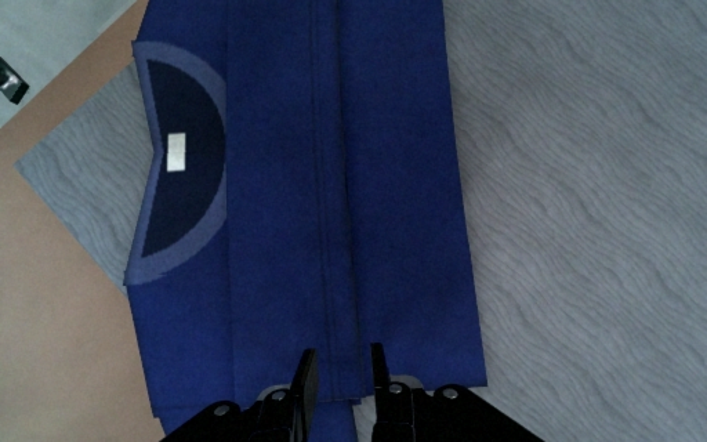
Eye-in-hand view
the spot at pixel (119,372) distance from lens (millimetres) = 258
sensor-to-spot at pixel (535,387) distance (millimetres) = 179
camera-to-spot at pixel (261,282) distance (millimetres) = 177
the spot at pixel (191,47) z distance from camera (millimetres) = 206
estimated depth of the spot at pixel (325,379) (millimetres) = 169
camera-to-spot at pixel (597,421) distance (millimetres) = 176
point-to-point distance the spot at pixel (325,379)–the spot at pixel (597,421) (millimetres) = 167
